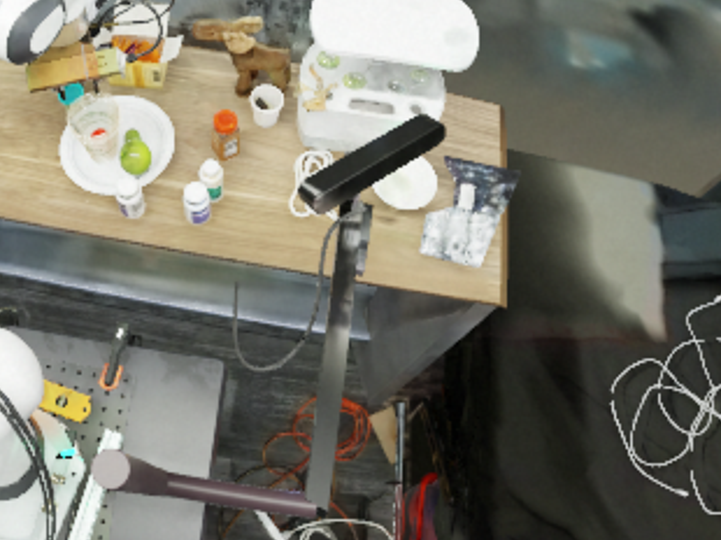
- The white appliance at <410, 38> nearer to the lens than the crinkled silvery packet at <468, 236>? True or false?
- True.
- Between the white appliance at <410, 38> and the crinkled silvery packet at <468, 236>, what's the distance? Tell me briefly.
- Just about 0.40 meters.
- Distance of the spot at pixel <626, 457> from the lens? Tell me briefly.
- 1.33 meters.
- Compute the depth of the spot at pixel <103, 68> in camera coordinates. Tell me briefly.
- It's 0.82 meters away.
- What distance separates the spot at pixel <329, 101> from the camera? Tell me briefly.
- Approximately 1.10 meters.
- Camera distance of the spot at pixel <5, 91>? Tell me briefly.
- That's 1.15 meters.
